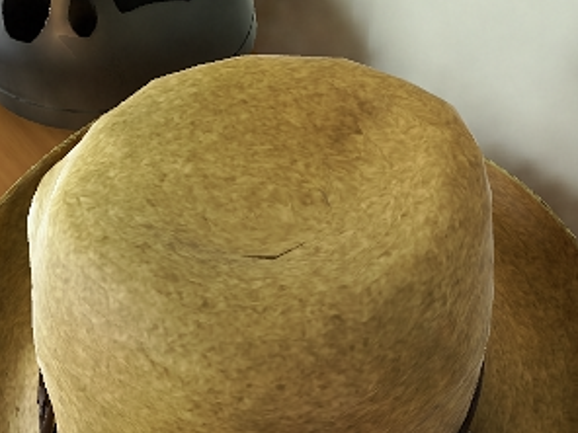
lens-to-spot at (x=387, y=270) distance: 0.273 metres
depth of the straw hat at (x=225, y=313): 0.265 metres
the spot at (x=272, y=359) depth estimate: 0.260 metres
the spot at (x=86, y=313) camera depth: 0.281 metres
